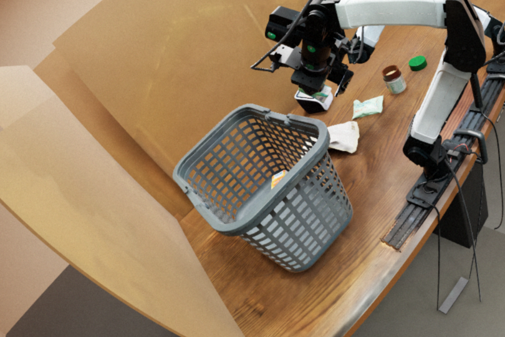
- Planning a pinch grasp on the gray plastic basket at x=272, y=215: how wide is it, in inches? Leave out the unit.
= 10.8
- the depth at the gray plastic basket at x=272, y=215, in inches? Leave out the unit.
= 23.6
